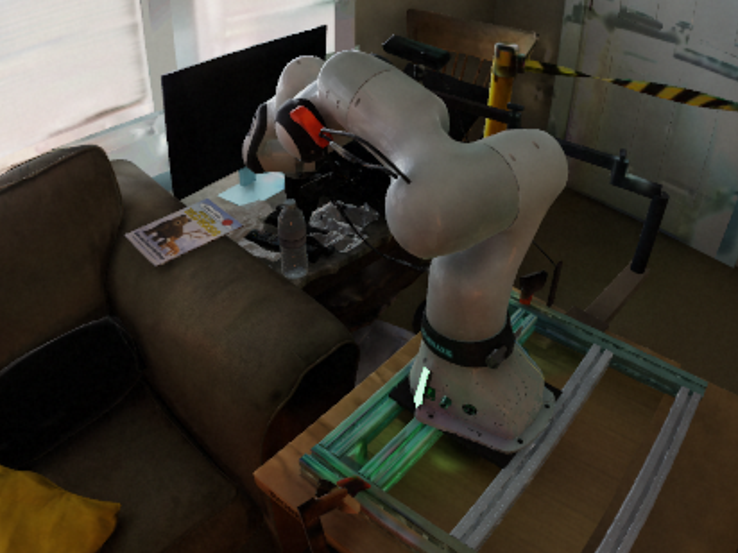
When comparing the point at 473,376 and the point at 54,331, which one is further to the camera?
the point at 54,331

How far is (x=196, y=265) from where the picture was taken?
1.180 m

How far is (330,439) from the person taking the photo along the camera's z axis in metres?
0.791

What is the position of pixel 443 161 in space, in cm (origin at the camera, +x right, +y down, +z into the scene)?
(7.8, -11.9, 60.0)

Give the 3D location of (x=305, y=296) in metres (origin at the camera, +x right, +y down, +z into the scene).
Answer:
(-0.124, 0.039, 1.140)

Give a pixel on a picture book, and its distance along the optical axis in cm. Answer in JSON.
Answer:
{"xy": [185, 235], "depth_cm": 124.9}

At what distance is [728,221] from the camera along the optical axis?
7.560ft

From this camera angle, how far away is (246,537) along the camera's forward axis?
1112mm

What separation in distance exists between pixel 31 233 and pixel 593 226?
233.4 cm

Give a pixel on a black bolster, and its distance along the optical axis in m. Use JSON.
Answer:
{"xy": [6, 426], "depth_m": 1.009}

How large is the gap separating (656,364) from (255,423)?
699 mm

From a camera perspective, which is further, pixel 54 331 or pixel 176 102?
pixel 176 102

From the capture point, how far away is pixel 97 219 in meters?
1.253

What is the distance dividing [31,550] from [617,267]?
232.0 cm

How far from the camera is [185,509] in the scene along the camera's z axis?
40.64 inches

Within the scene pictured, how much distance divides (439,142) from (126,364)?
892mm

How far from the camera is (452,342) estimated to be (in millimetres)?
742

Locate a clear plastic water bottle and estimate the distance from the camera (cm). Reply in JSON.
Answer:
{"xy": [298, 235], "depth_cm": 129.9}

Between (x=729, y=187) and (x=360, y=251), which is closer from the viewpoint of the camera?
(x=360, y=251)

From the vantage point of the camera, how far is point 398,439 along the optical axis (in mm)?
791
